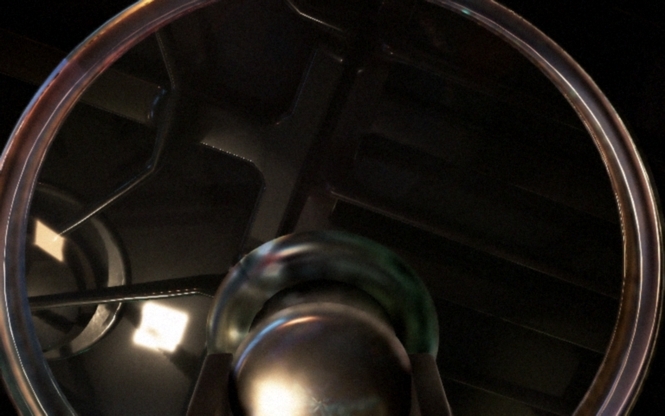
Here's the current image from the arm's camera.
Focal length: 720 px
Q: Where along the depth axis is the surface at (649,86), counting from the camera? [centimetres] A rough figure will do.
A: 35 centimeters
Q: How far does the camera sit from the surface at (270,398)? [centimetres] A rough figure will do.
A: 16 centimeters
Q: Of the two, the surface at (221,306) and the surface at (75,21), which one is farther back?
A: The surface at (75,21)
